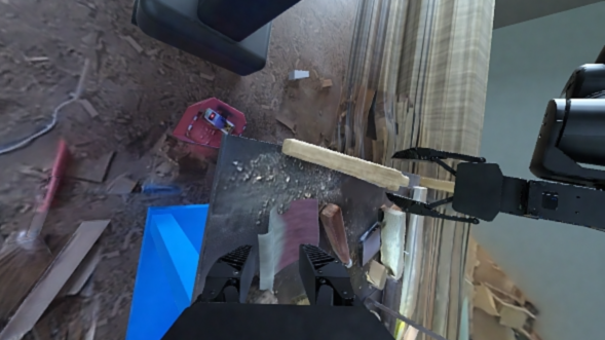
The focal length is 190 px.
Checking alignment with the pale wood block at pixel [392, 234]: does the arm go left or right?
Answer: Pretty sure it's right.
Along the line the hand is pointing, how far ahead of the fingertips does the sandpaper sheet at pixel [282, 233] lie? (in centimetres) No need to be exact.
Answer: About 8 cm along the axis.
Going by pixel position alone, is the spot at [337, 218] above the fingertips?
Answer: Yes.
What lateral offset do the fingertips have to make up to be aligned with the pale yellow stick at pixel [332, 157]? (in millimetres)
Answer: About 87 mm right.
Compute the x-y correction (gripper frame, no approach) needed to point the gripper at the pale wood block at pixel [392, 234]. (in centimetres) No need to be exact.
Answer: It's 28 cm right and 7 cm down in the gripper's frame.
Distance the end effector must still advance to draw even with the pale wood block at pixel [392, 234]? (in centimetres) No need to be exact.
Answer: I'd say 29 cm.
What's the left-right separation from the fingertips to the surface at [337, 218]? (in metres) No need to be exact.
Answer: Roughly 0.10 m right.
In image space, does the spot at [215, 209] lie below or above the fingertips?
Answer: The spot at [215, 209] appears above the fingertips in the image.
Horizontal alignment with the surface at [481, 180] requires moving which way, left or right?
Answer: Right.
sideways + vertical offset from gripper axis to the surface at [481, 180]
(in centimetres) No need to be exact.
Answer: To center the surface at [481, 180] on the tool axis, the gripper moves 29 cm right and 7 cm up.
